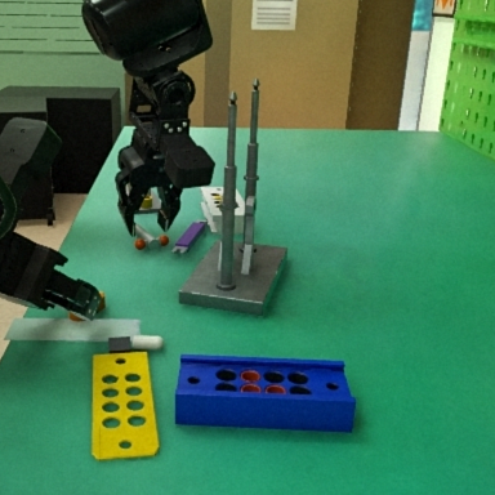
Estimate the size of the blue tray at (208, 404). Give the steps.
True size ≈ 15.0 cm
Edges: (176, 389), (354, 397)
Apparent size = √((354 − 176)² + (397 − 389)²) = 178 px
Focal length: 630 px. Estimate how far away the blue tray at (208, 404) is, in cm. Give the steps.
Depth = focal length × true size / apparent size = 630 × 15.0 / 178 = 53.1 cm
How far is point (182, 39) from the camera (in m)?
0.77
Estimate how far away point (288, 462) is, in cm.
49.2
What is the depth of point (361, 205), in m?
1.10
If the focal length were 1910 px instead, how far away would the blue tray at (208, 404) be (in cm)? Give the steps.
Depth = focal length × true size / apparent size = 1910 × 15.0 / 178 = 161.0 cm
